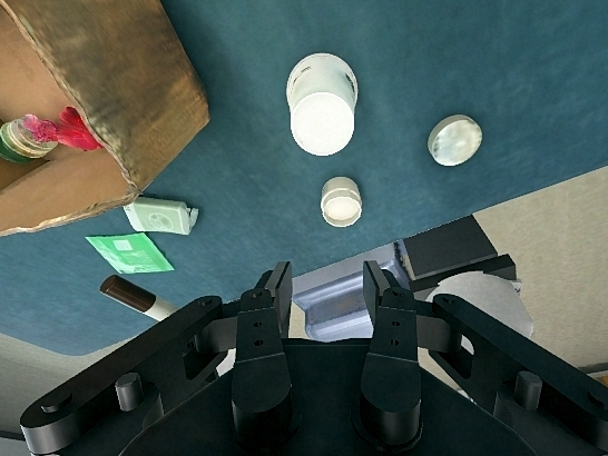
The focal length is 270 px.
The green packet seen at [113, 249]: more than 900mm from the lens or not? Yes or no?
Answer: No
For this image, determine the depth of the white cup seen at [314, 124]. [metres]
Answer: Roughly 0.225m
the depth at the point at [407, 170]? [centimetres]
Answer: Roughly 33.8cm
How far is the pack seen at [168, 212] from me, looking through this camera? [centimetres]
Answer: Roughly 37.7cm
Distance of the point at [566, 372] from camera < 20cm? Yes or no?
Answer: Yes
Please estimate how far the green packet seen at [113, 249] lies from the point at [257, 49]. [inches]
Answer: Roughly 14.8in
